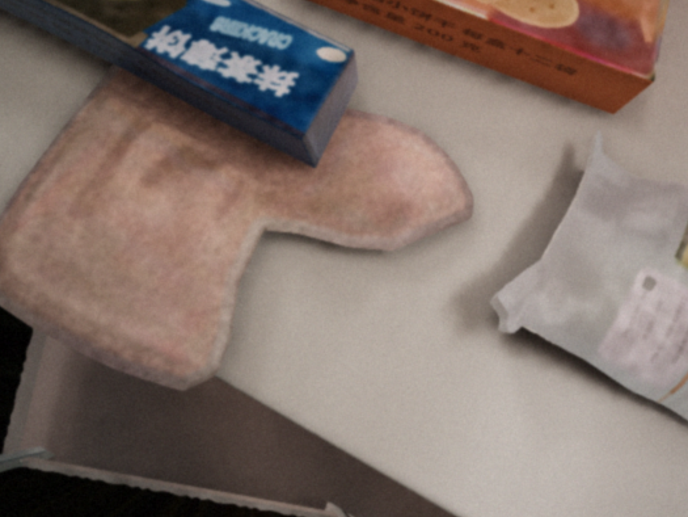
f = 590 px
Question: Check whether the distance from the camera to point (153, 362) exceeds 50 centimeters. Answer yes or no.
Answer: no

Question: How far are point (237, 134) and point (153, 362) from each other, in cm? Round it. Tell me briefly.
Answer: Close to 12 centimeters.

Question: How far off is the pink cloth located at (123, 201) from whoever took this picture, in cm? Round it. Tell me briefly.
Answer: Roughly 27 centimeters from the viewpoint.

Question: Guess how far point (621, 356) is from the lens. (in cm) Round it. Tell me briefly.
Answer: 28 centimeters or so.

